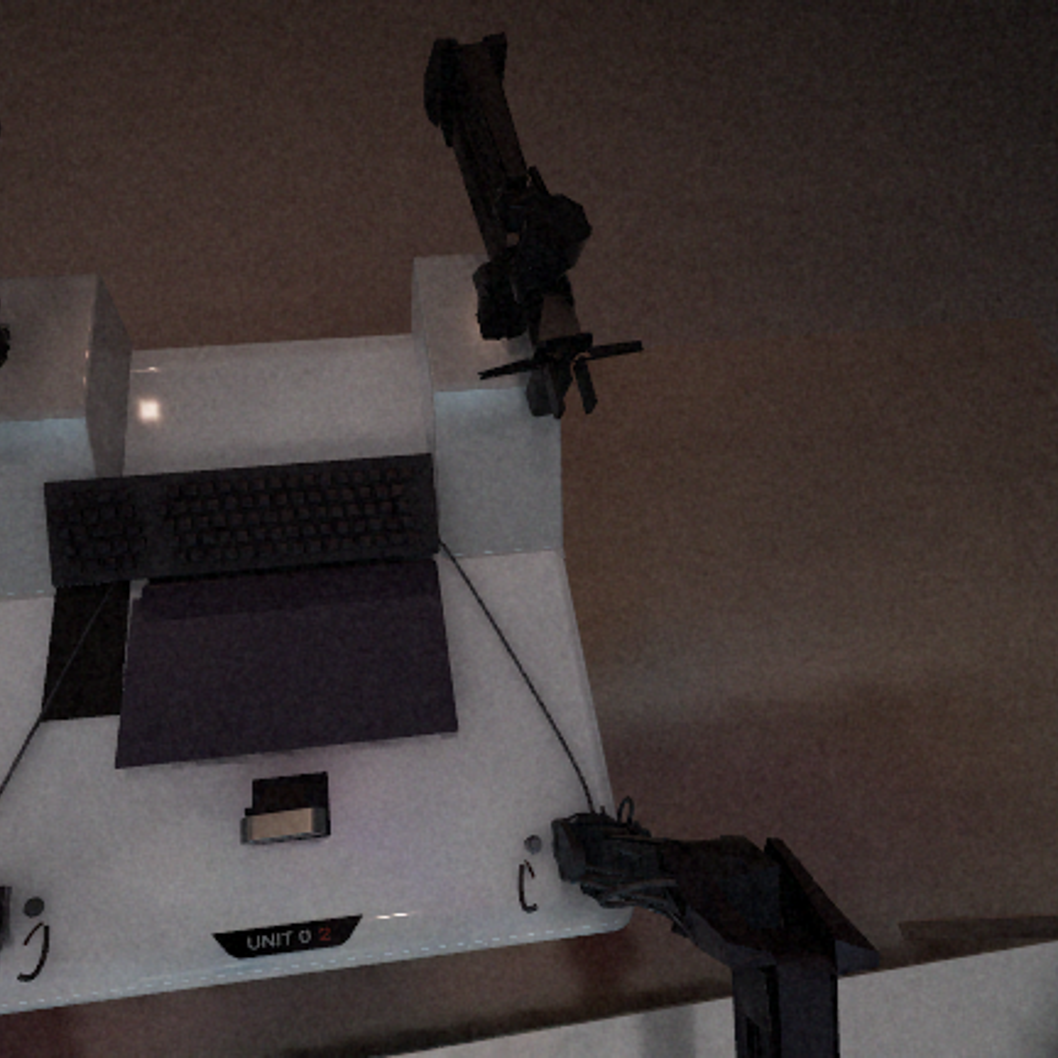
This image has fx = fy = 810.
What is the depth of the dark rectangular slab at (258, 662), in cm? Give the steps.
Real span ≈ 35.6 cm
Edge pixels: (125, 677), (447, 642)
Apparent span = √((447 - 125)² + (677 - 642)²) = 324 px
Depth = focal length · real span / apparent span = 810 · 35.6 / 324 = 89.0 cm
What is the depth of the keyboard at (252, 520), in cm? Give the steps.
Real span ≈ 43.4 cm
Edge pixels: (49, 536), (435, 507)
Apparent span = √((435 - 49)² + (536 - 507)²) = 387 px
Depth = focal length · real span / apparent span = 810 · 43.4 / 387 = 90.8 cm
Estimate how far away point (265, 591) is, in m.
0.949
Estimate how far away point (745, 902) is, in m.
0.477
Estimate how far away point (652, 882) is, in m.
0.484
